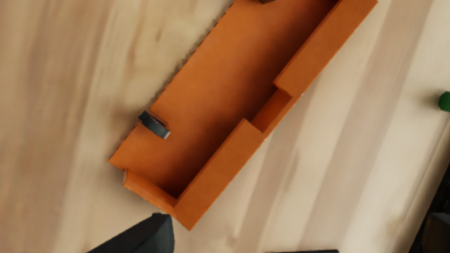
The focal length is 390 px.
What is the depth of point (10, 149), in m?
0.194
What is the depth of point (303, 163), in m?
0.248
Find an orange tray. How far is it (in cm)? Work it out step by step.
Location: (286, 17)
Edges: (199, 44), (285, 115)
Apparent size = √((285 - 199)² + (115 - 44)²) = 112 px
Physical size ≈ 5.8 cm
Distance from the camera = focal length · physical size / apparent size = 390 · 5.8 / 112 = 20.2 cm
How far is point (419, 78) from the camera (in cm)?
25.4
